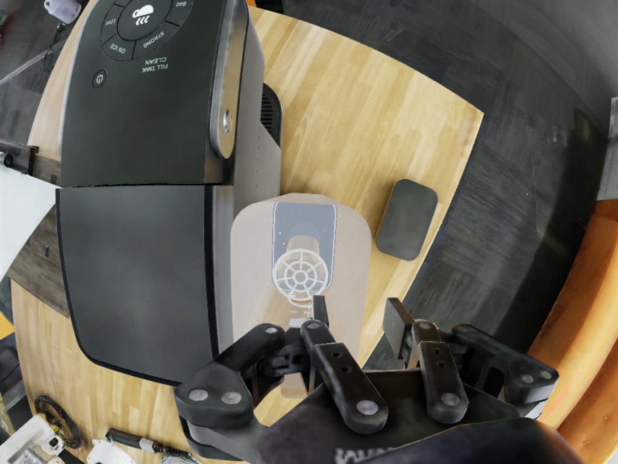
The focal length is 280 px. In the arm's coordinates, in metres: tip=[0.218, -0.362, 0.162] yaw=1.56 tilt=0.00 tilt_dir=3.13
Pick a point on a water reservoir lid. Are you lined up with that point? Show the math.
Water reservoir lid: pixel (407, 214)
Going straight down, the gripper lands at: (332, 250)
Gap right in the image ≈ 0.120 m
Gap up in the image ≈ 0.043 m
Image right, in the arm's axes = (cos(yaw), sin(yaw)) = (cos(1.56), sin(1.56)) = (0.011, 1.000)
Image up, in the arm's axes = (-sin(yaw), cos(yaw)) = (-1.000, 0.011)
Move = gap right × image right + gap up × image up = 0.120 × (0.011, 1.000) + 0.043 × (-1.000, 0.011) = (-0.042, 0.120) m
Target = tip + move = (0.218, -0.362) + (-0.042, 0.120) = (0.176, -0.242) m
Distance to move = √((-0.042)² + 0.120²) = 0.127 m
Lined up (within 0.02 m)? 0.127 ≥ 0.02, so no
